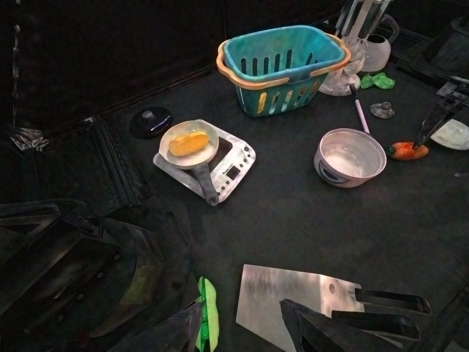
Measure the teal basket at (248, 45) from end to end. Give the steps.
Actual size ≈ 25.7 cm
Endpoints: (231, 81), (349, 52)
Size in the image = √((349 − 231)² + (81 − 52)²) = 122 px
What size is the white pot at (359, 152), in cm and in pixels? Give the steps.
Actual size ≈ 11.8 cm
Endpoints: (333, 130), (362, 183)
Size in the image = √((362 − 333)² + (183 − 130)²) = 60 px
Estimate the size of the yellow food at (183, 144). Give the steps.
Actual size ≈ 8.0 cm
Endpoints: (169, 148), (208, 138)
Size in the image = √((208 − 169)² + (148 − 138)²) = 40 px
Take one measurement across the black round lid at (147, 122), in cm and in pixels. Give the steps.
Actual size ≈ 11.3 cm
Endpoints: (129, 129), (172, 115)
Size in the image = √((172 − 129)² + (129 − 115)²) = 45 px
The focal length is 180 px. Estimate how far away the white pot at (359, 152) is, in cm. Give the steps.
Depth = focal length × actual size ÷ size in the image = 180 × 11.8 ÷ 60 = 35.4 cm
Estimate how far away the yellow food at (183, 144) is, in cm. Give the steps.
Depth = focal length × actual size ÷ size in the image = 180 × 8.0 ÷ 40 = 36.0 cm
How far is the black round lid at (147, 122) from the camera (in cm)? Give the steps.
Depth = focal length × actual size ÷ size in the image = 180 × 11.3 ÷ 45 = 45.2 cm
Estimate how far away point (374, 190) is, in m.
0.35
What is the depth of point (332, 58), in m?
0.39
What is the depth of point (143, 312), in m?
0.24
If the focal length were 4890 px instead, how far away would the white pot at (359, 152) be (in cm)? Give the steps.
Depth = focal length × actual size ÷ size in the image = 4890 × 11.8 ÷ 60 = 961.7 cm
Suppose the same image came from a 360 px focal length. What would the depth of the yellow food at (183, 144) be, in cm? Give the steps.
Depth = focal length × actual size ÷ size in the image = 360 × 8.0 ÷ 40 = 72.0 cm
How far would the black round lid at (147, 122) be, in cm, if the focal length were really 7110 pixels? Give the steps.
Depth = focal length × actual size ÷ size in the image = 7110 × 11.3 ÷ 45 = 1785.4 cm
